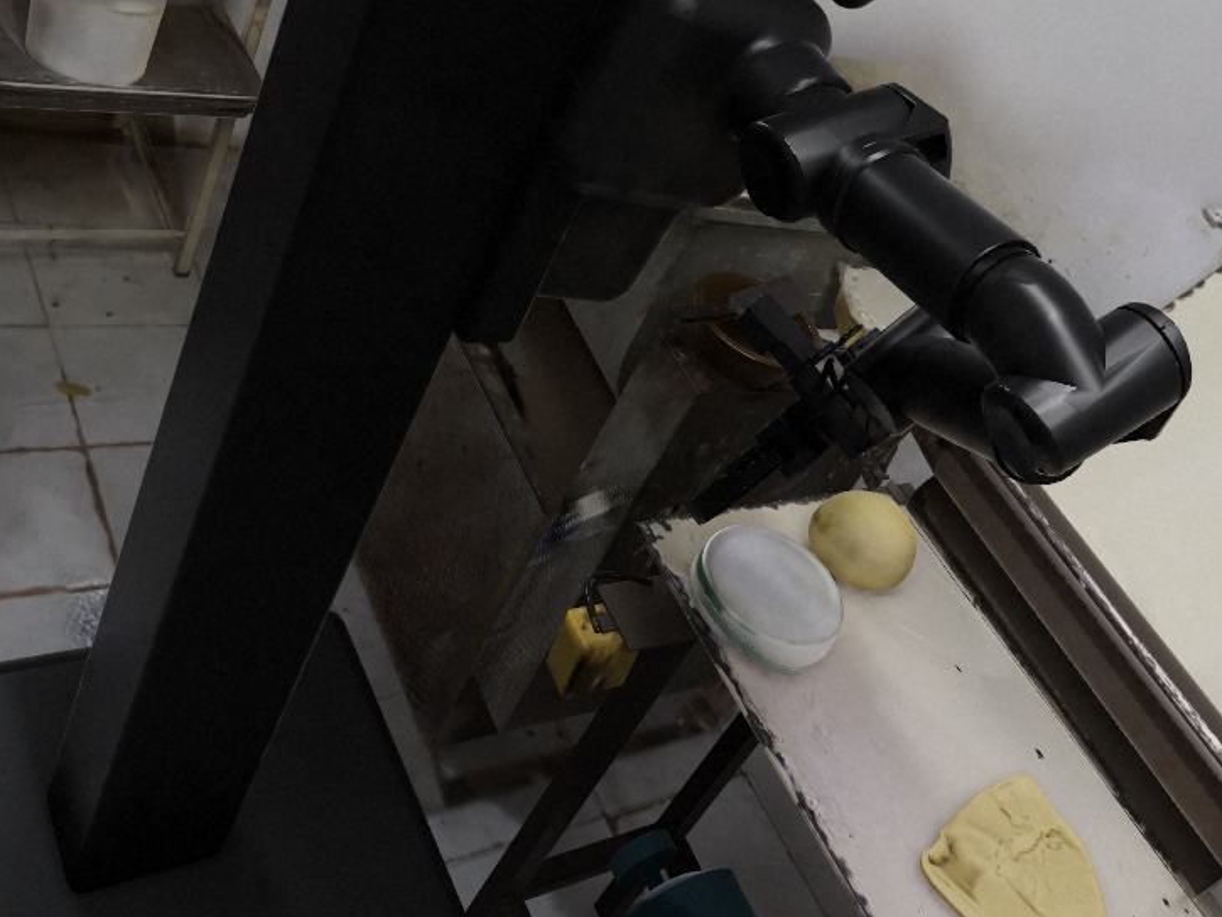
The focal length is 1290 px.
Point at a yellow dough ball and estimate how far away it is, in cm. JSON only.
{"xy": [878, 531], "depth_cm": 141.6}
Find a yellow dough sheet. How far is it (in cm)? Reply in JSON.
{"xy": [1013, 831], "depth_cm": 126.3}
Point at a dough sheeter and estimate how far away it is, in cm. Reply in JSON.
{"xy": [1067, 642], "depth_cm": 138.5}
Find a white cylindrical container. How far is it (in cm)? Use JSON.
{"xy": [83, 26], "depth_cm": 208.5}
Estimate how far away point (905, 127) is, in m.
0.996
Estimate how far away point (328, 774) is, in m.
1.801
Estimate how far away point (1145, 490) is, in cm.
156.8
